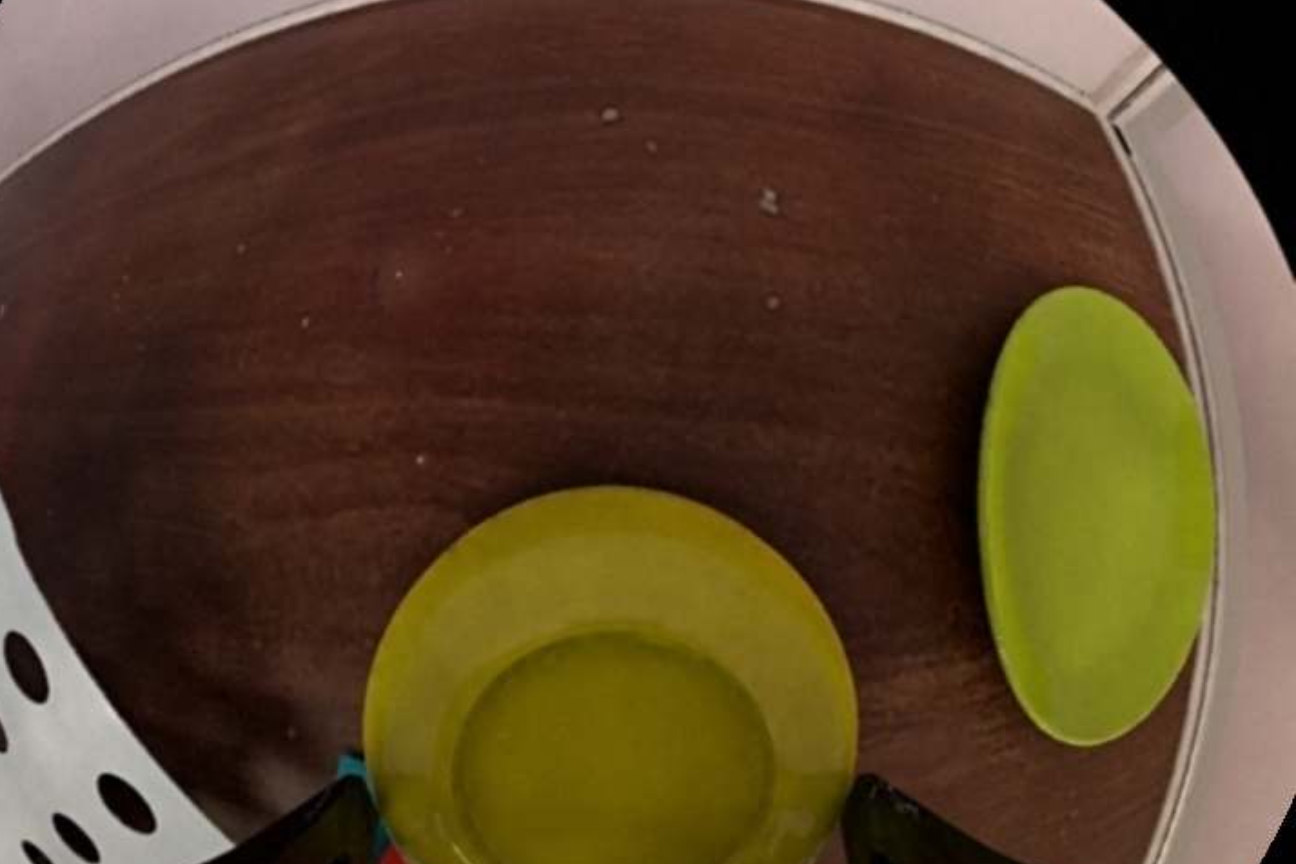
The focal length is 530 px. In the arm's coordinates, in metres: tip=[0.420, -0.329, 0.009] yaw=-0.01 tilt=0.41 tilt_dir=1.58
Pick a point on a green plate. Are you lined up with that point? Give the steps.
Green plate: at (1100, 481)
Going straight down, the gripper lands at: (610, 732)
Offset right in the image ≈ 0.171 m
Offset up in the image ≈ 0.065 m
Image right, in the arm's axes = (cos(yaw), sin(yaw)) = (cos(-0.01), sin(-0.01)) = (1.000, -0.010)
Image up, in the arm's axes = (-sin(yaw), cos(yaw)) = (0.010, 1.000)
Move = offset right * image right + offset up * image up = 0.171 * (1.000, -0.010) + 0.065 * (0.010, 1.000) = (0.172, 0.063) m
Goal = tip + move = (0.420, -0.329) + (0.172, 0.063) = (0.592, -0.266) m
Length of the move = sqrt(0.172^2 + 0.063^2) = 0.183 m
Lined up (within 0.02 m)? 0.183 >= 0.02, so no
